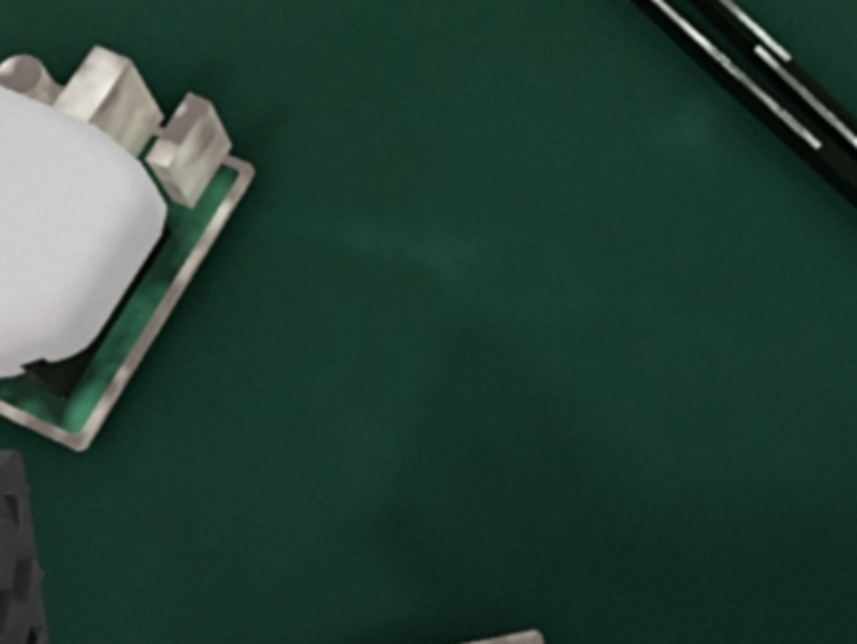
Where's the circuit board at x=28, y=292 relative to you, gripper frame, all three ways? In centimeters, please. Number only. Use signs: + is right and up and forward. (-5.5, 0.2, 5.1)
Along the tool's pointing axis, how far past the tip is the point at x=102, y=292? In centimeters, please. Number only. 5.6
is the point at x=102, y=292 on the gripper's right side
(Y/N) N
